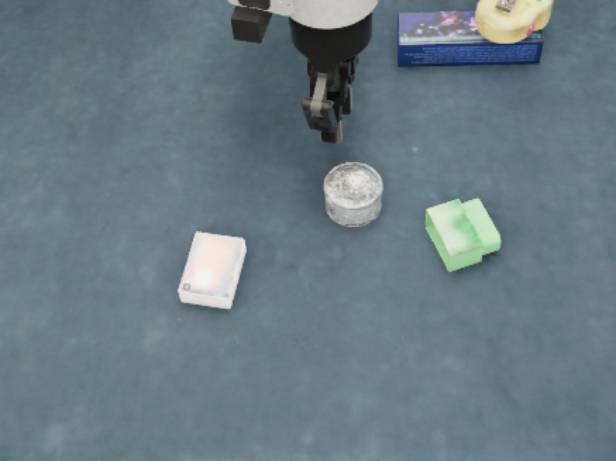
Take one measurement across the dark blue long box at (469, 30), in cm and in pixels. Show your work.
True size ≈ 6.2 cm
Endpoints: (469, 11), (470, 66)
Apparent size = √((470 - 469)² + (66 - 11)²) = 55 px
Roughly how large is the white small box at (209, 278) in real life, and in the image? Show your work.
True size ≈ 7.6 cm
Endpoints: (202, 305), (221, 235)
Apparent size = √((221 - 202)² + (305 - 235)²) = 73 px
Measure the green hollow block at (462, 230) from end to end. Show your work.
True size ≈ 6.8 cm
Endpoints: (448, 202), (478, 262)
Apparent size = √((478 - 448)² + (262 - 202)²) = 67 px
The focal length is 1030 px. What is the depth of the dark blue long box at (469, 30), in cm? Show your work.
Distance = focal length · true size / apparent size = 1030 · 6.2 / 55 = 116.1 cm
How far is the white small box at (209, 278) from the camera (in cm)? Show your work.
Distance = focal length · true size / apparent size = 1030 · 7.6 / 73 = 107.2 cm
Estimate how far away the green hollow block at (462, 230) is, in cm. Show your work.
Distance = focal length · true size / apparent size = 1030 · 6.8 / 67 = 104.5 cm
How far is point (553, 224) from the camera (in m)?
1.072
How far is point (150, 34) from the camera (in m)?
1.259
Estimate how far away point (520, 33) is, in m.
1.142
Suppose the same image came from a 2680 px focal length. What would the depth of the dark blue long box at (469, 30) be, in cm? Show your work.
Distance = focal length · true size / apparent size = 2680 · 6.2 / 55 = 302.1 cm
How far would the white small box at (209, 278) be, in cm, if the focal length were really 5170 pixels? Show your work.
Distance = focal length · true size / apparent size = 5170 · 7.6 / 73 = 538.2 cm
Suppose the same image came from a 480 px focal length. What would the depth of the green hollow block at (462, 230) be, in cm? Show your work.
Distance = focal length · true size / apparent size = 480 · 6.8 / 67 = 48.7 cm
